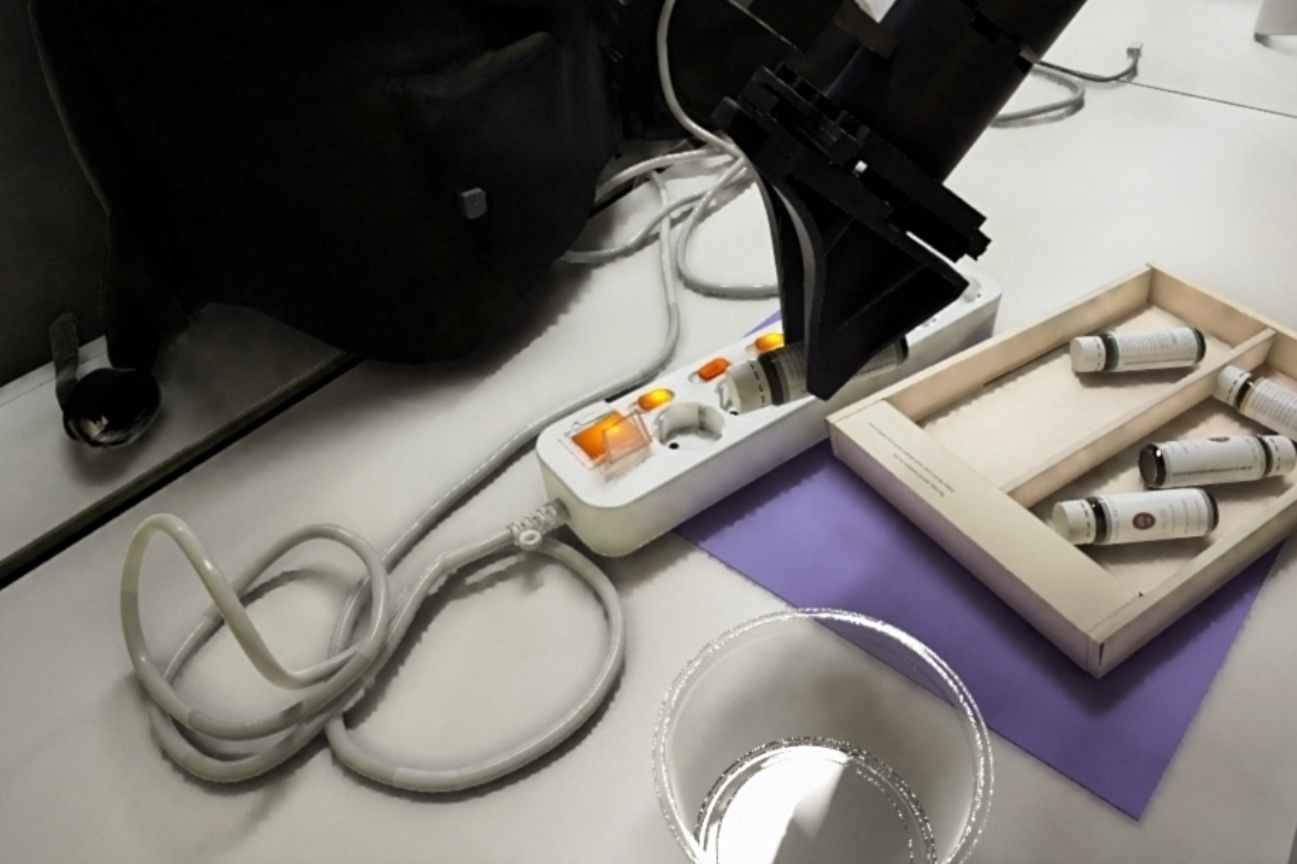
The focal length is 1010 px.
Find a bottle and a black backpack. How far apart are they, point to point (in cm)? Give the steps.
Bottle: pixel (782, 361), depth ~ 42.3 cm
Black backpack: pixel (392, 3), depth ~ 58.4 cm
Difference across the image ~ 29.6 cm
Depth difference = 58.4 - 42.3 = 16.1 cm
Straight-line distance = sqrt(difference across the image**2 + depth difference**2) = sqrt(29.6**2 + 16.1**2) = 33.7 cm
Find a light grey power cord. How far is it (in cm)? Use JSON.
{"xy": [382, 632], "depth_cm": 44.8}
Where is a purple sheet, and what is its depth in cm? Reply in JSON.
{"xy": [774, 538], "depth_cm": 52.3}
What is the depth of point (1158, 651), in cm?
46.3
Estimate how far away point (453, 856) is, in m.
0.395
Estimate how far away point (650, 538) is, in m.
0.516
